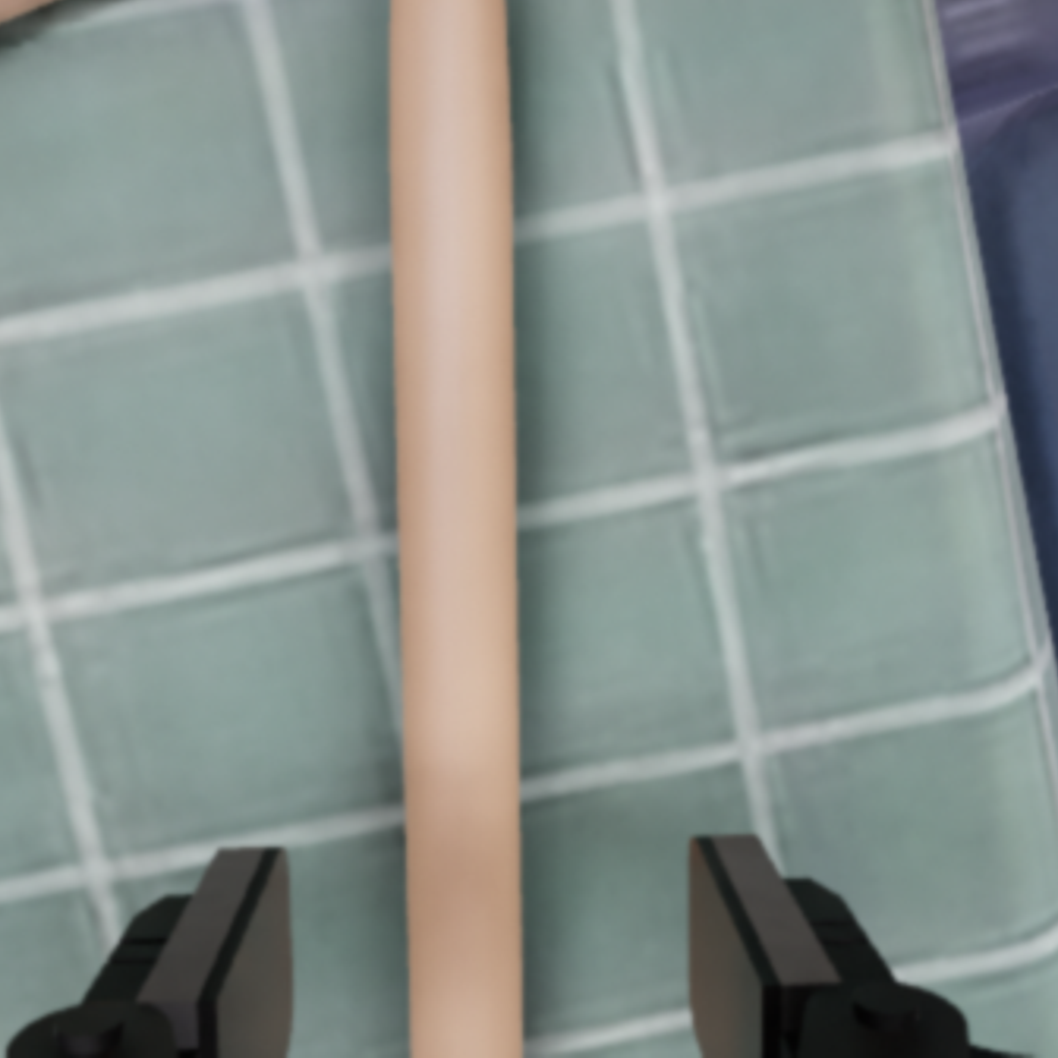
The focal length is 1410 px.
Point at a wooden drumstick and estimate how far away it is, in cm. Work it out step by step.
Position in the image: (436, 351)
Endpoints: (397, 491), (516, 490)
Apparent size = √((516 - 397)² + (491 - 490)²) = 119 px
Physical size ≈ 1.6 cm
Distance = focal length · physical size / apparent size = 1410 · 1.6 / 119 = 19.0 cm
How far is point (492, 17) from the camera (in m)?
0.175
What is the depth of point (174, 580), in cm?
19.8
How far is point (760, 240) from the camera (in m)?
0.193
